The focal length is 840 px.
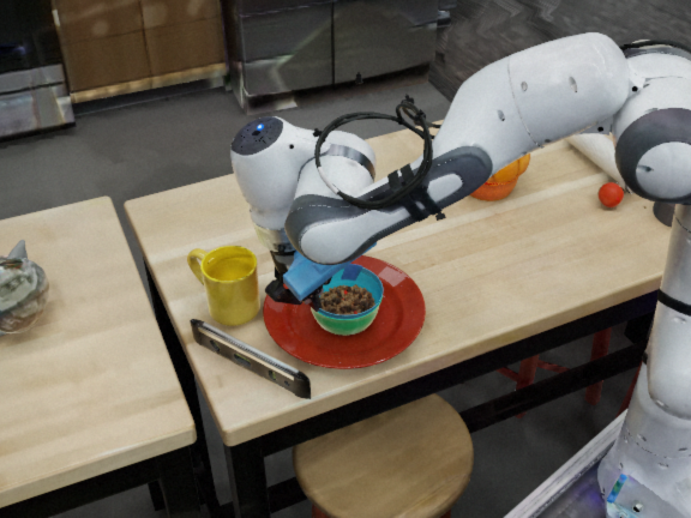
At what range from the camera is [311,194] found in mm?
977

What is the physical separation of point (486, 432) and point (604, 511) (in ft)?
3.621

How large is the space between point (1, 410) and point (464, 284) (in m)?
0.745

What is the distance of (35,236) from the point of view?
150.7 cm

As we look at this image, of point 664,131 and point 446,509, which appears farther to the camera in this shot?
point 446,509

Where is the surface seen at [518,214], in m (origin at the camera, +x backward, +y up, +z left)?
(-1.560, 0.084, -0.324)

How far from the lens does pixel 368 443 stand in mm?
1548

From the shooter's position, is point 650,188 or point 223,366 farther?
point 223,366

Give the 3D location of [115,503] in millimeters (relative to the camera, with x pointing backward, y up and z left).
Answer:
(-2190, -636, 598)

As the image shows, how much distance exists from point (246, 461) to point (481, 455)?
1.185 m

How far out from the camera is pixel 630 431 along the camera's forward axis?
1206 millimetres

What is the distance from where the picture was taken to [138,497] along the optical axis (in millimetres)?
2204

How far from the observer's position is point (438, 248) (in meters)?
1.484

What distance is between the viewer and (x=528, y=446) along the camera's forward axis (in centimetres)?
233.8

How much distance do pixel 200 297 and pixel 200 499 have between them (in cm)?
96.9

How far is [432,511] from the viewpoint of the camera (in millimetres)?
1439

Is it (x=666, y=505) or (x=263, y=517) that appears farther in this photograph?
(x=263, y=517)

